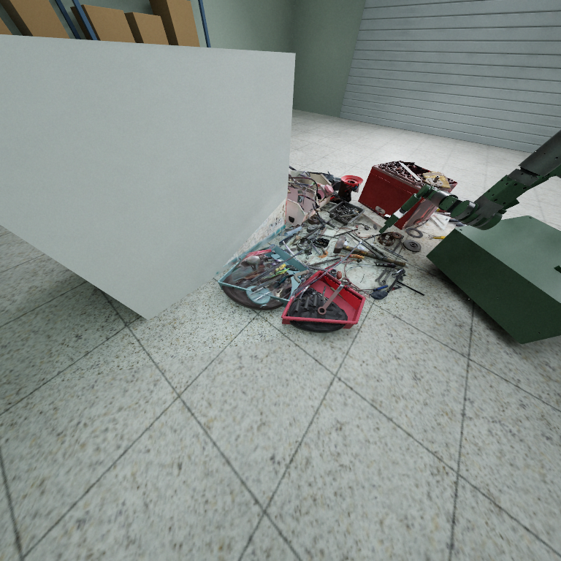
(1) Is the point at 522,441 at less than 50 inches from the camera? (Y/N)
Solution: Y
(2) Compute the depth of the red plastic basket located at 354,306 in camera coordinates. [inches]
Solution: 30.7
(3) Given 56 inches, is the point at 191,397 nearer the camera than that? (Y/N)
Solution: Y
